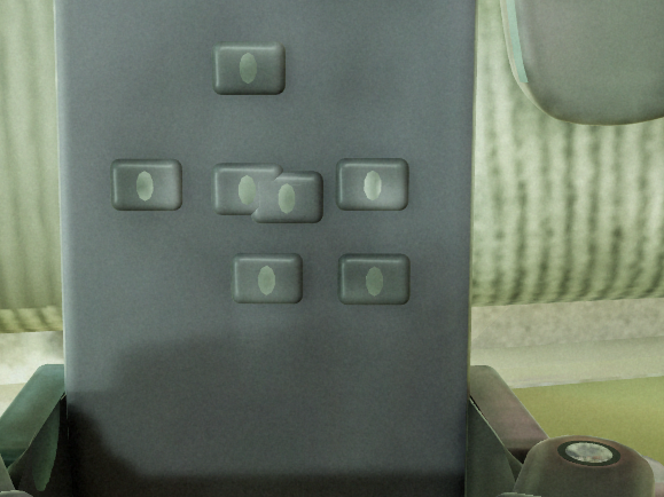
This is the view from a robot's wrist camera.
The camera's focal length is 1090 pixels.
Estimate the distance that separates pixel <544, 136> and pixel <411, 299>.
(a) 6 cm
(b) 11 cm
b
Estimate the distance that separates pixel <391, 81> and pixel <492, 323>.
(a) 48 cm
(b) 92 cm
b
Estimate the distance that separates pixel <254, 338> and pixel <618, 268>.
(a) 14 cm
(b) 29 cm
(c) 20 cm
a
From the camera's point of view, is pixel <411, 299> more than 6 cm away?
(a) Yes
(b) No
a
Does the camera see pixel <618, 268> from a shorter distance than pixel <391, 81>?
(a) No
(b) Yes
a
